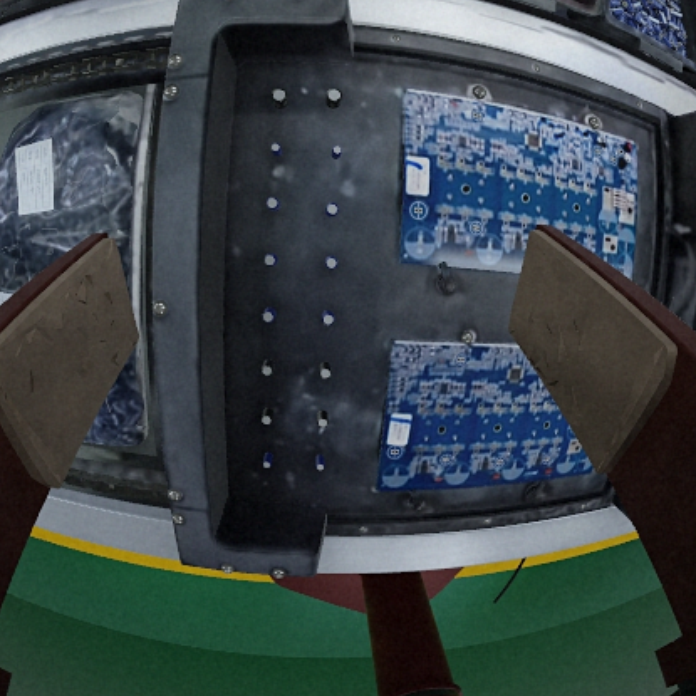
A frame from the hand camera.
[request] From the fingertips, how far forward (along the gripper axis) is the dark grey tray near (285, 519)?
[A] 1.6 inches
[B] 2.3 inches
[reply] [B]
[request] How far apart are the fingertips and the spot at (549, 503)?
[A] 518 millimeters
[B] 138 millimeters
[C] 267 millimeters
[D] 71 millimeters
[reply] [C]
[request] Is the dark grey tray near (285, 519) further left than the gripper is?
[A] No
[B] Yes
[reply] [B]
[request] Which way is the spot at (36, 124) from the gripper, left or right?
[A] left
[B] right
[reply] [A]
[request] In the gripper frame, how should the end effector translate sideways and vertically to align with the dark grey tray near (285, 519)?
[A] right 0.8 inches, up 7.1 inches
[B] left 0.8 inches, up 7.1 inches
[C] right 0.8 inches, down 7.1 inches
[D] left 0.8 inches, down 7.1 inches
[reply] [D]
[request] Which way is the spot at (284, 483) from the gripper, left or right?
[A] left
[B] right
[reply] [A]
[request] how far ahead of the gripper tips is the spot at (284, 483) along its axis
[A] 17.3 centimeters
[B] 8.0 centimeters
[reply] [B]
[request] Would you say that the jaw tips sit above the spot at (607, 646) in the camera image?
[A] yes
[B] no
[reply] [A]
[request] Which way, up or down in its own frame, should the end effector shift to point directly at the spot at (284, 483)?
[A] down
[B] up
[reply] [A]
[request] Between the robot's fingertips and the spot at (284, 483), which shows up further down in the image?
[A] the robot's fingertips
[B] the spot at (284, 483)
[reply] [B]
